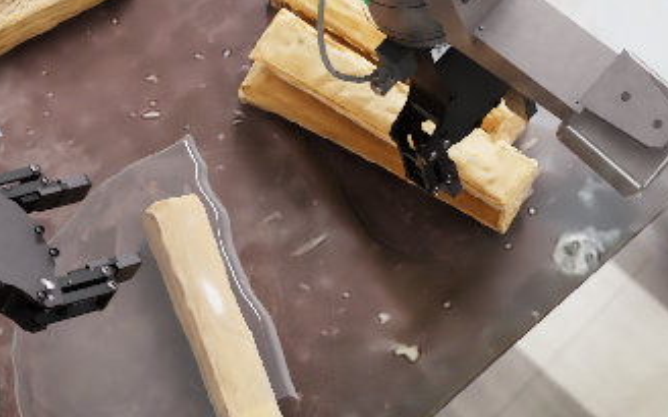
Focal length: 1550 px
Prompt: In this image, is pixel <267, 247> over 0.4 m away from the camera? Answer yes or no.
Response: Yes

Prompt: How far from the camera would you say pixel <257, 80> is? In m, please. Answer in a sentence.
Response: Seen from the camera, pixel <257, 80> lies at a depth of 0.95 m.

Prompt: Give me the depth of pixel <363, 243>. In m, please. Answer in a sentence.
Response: Pixel <363, 243> is at a depth of 0.93 m.

